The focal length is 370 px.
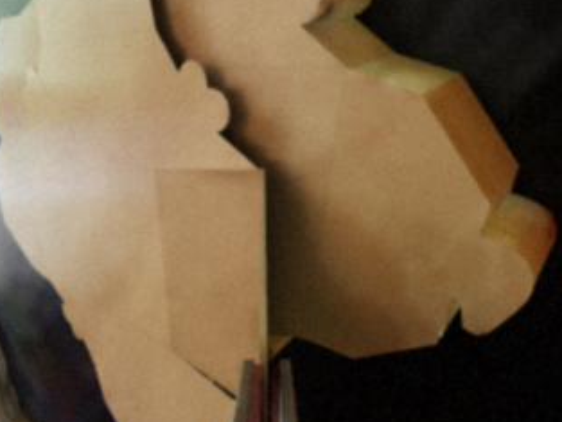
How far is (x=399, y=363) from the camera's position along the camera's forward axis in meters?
0.220

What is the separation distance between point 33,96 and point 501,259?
0.301 meters

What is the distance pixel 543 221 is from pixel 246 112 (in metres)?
0.131

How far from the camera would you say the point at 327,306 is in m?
0.183

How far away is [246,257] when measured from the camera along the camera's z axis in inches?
7.01

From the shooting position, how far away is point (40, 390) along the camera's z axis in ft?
1.934

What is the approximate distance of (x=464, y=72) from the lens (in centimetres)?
15.3

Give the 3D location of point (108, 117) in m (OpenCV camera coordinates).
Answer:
(-0.099, -0.055, 0.210)

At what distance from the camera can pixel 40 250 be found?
12.85 inches

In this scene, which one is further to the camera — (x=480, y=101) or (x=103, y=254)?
(x=103, y=254)

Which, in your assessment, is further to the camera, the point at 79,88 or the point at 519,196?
the point at 79,88

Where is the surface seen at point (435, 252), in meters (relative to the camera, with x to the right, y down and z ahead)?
(0.059, 0.015, 0.146)

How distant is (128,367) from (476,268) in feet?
0.822

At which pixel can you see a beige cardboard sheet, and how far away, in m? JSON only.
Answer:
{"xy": [119, 121], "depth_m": 0.205}

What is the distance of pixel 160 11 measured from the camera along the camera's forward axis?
178mm

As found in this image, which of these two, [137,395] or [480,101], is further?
[137,395]

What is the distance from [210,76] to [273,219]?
0.247 feet

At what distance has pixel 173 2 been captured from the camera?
17.2 cm
